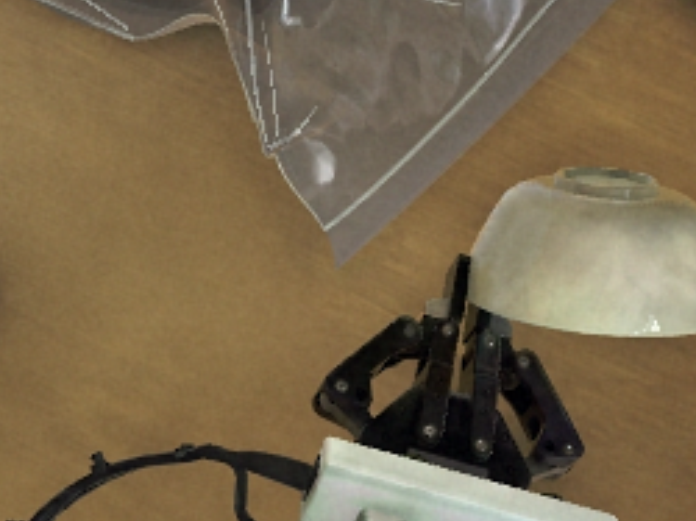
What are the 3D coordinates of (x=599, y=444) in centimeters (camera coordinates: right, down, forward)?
(12.4, 9.1, 142.0)

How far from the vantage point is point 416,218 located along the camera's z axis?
147.5 centimetres

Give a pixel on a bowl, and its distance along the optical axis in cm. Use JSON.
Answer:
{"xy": [533, 252], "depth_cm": 134.5}

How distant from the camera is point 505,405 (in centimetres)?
143.0

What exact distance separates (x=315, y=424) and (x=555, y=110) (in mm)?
213

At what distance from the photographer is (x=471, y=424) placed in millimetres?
1334

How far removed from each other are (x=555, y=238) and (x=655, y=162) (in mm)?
160

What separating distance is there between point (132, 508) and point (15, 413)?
0.261ft

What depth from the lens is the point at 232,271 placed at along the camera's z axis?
1467mm

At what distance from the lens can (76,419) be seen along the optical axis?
1.436m

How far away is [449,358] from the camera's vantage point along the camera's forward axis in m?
1.351

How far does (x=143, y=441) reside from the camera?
1.430 meters

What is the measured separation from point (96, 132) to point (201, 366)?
0.479 feet

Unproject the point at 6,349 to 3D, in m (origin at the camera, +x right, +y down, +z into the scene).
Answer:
(-0.173, 0.045, 1.453)

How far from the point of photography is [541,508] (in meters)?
1.230
